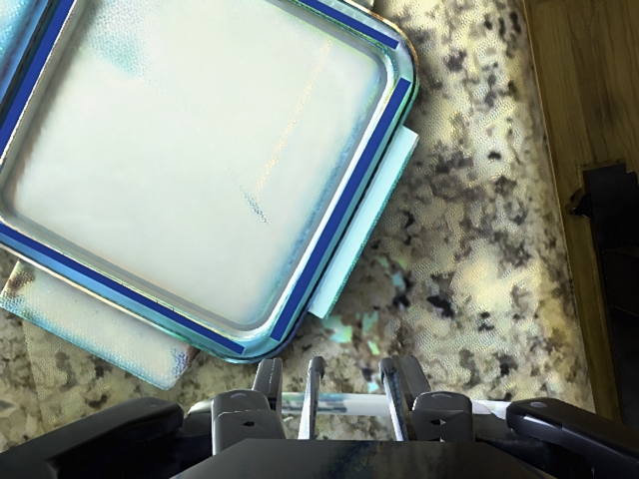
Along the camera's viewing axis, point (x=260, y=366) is 8 inches out.
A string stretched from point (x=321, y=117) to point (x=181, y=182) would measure 3 inches.
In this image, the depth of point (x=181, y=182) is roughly 14 inches.
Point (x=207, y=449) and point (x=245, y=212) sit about 8 inches from each other.
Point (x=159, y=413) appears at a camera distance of 6 inches.
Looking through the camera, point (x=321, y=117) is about 14 inches away.
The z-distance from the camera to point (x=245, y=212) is 14 inches.
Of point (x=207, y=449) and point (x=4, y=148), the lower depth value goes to point (x=207, y=449).
